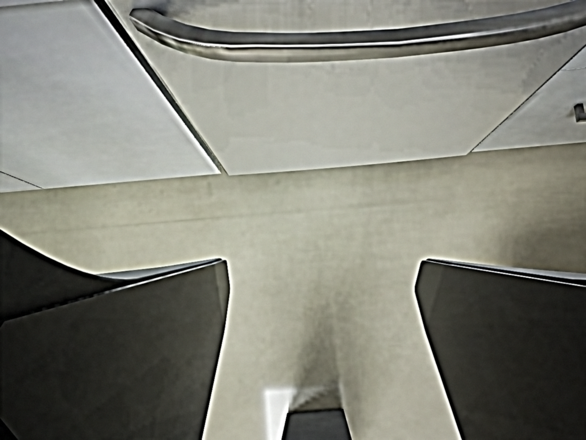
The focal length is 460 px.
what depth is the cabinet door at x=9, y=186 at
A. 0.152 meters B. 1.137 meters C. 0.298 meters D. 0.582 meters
B

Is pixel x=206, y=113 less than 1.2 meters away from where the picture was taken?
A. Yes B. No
A

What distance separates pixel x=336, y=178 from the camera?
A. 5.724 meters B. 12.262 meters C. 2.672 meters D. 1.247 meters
D

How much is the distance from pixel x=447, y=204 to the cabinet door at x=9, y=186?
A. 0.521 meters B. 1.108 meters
B

